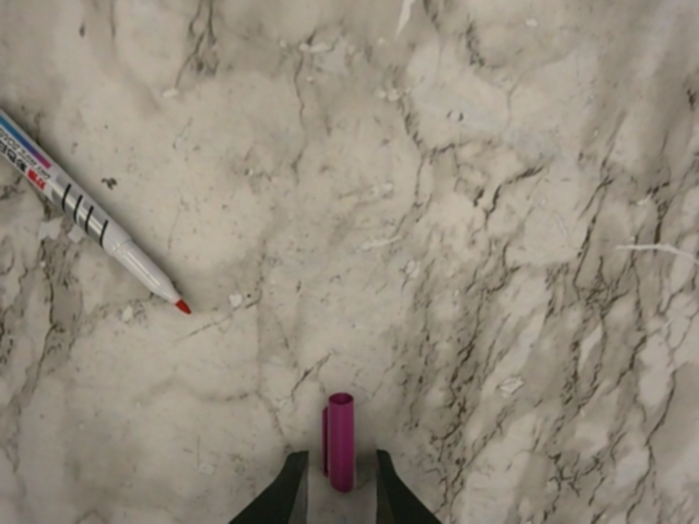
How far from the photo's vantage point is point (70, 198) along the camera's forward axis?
0.152 metres

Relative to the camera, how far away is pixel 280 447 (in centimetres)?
18.7

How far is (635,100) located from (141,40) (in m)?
0.184

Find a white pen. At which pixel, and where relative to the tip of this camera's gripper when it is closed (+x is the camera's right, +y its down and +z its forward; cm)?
[76,206], offset (-9.8, -11.7, -2.3)

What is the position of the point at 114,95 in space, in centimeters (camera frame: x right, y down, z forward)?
(-8.8, -6.2, 15.4)

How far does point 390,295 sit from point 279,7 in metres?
0.116

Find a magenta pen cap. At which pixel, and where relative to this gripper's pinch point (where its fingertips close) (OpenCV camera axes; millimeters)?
(344, 429), offset (1, -26, -4)

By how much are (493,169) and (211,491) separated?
0.190 metres

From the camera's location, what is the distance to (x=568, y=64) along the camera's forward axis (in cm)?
15.2

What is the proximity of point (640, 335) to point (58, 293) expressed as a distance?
24.5 centimetres

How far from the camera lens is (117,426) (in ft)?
0.606

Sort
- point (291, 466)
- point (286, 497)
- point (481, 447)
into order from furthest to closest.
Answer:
point (481, 447)
point (291, 466)
point (286, 497)

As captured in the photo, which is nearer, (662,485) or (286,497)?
(286,497)

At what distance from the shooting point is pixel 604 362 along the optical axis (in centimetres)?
17.8

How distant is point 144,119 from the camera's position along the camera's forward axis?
0.156 metres

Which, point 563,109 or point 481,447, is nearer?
point 563,109

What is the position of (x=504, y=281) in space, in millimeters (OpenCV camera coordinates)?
(64, 8, 170)

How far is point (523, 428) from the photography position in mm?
185

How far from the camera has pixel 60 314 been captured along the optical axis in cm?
17.3
